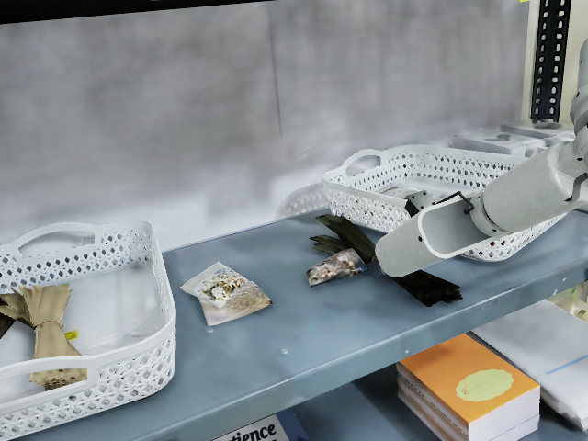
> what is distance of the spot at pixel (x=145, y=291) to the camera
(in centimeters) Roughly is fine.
It's 65 centimetres away.
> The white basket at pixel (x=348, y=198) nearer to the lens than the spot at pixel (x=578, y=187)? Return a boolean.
false
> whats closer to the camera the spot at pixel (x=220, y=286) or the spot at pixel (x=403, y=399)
The spot at pixel (x=220, y=286) is nearer the lens.
